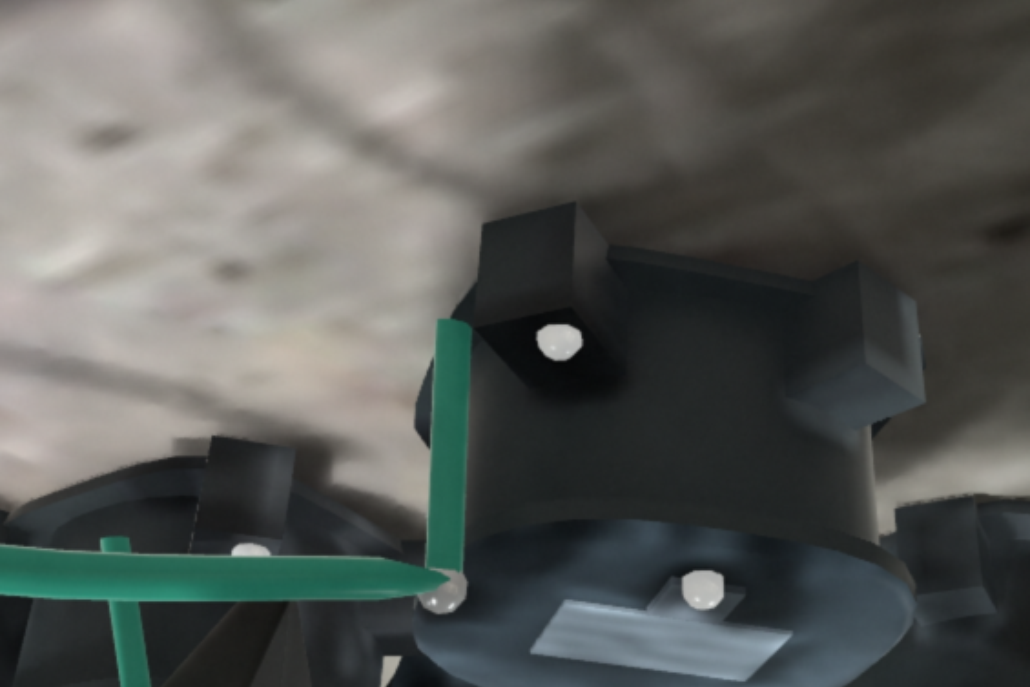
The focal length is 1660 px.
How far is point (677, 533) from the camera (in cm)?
10.4
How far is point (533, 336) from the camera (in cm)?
10.8
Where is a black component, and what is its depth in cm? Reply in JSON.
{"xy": [680, 536], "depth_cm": 10.4}
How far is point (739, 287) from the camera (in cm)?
11.6
